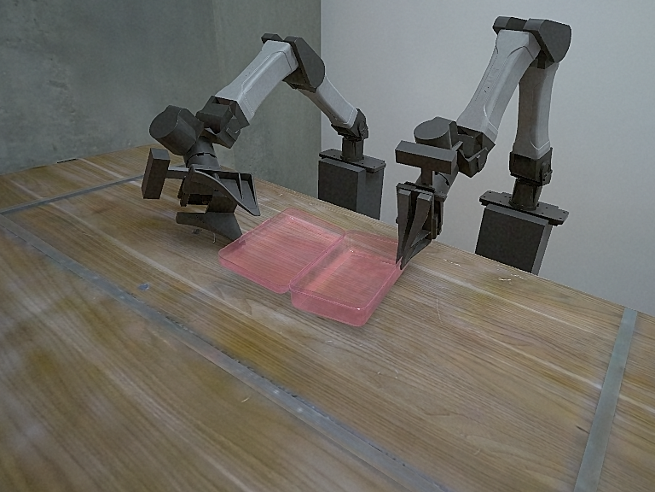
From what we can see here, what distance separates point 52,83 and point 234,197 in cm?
69.4

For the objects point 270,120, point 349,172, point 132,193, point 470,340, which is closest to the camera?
point 470,340

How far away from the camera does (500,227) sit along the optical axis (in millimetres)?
980

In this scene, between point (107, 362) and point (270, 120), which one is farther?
point (270, 120)

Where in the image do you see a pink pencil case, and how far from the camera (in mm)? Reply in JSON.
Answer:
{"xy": [350, 267], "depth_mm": 738}

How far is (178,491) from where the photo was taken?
40.1cm

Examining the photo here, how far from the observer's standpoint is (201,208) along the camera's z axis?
0.93 meters

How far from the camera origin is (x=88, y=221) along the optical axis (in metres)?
0.87

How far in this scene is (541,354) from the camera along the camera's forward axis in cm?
55.5

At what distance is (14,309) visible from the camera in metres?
0.63

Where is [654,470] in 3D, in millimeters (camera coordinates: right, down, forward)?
(332, 227, 409)

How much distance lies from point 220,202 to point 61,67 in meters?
0.64

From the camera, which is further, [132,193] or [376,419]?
[132,193]

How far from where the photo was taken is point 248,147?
1.63 m

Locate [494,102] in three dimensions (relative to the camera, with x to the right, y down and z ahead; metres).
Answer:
(0.287, -0.247, 0.718)

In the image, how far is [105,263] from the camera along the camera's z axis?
737 mm

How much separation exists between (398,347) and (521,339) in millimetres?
177

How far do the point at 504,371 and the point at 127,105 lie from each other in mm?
1182
